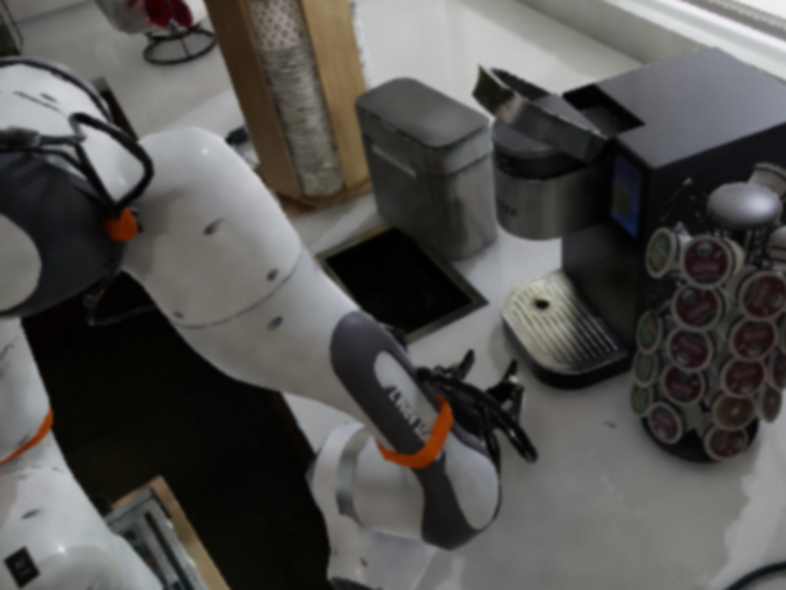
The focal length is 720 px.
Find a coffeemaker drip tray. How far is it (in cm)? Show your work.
Location: (581, 350)
Edges: (526, 366), (595, 308)
Size in the image = √((595 − 526)² + (366 − 308)²) = 90 px
Actual size ≈ 13.3 cm
Depth = focal length × actual size ÷ size in the image = 720 × 13.3 ÷ 90 = 106.4 cm
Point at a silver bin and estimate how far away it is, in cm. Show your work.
Location: (435, 183)
Edges: (414, 79), (453, 260)
Size in the image = √((453 − 414)² + (260 − 79)²) = 185 px
Actual size ≈ 30.8 cm
Depth = focal length × actual size ÷ size in the image = 720 × 30.8 ÷ 185 = 119.9 cm
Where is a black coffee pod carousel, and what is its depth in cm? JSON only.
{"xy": [741, 201], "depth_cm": 68.4}
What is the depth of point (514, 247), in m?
1.21
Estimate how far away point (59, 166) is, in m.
0.40
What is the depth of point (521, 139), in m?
0.83
